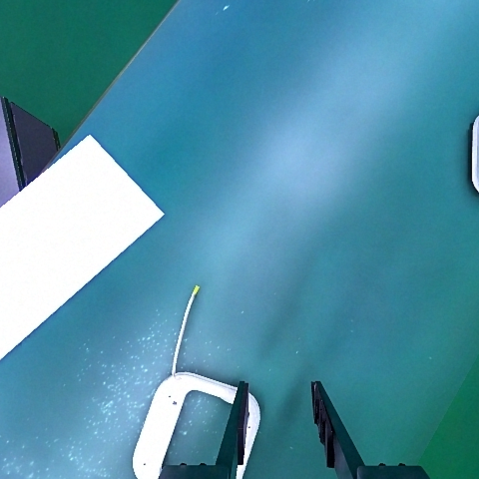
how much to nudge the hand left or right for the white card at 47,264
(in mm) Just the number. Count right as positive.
-201

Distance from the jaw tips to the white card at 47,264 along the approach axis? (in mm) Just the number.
32

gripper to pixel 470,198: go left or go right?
right

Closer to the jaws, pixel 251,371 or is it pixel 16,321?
pixel 251,371

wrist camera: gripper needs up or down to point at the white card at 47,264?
up

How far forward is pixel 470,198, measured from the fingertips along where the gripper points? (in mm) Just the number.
54

